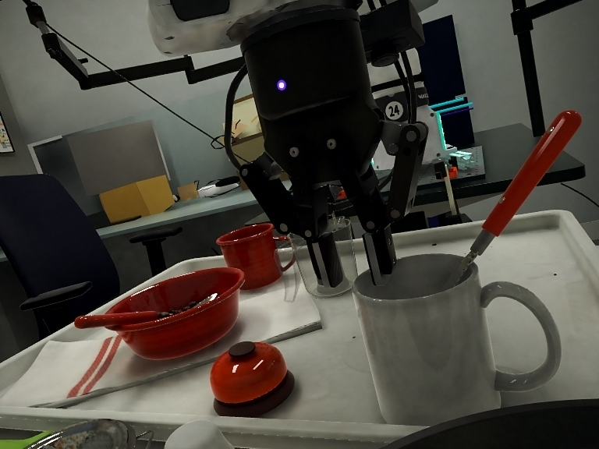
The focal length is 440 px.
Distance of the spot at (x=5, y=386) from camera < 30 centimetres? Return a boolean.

False

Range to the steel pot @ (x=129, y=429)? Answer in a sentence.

The steel pot @ (x=129, y=429) has a depth from the camera of 30.5 centimetres.

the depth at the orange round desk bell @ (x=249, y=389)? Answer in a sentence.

From where the picture was taken, the orange round desk bell @ (x=249, y=389) is about 33.6 centimetres away.

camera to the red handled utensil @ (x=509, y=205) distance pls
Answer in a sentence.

The red handled utensil @ (x=509, y=205) is at a depth of 26.7 centimetres.

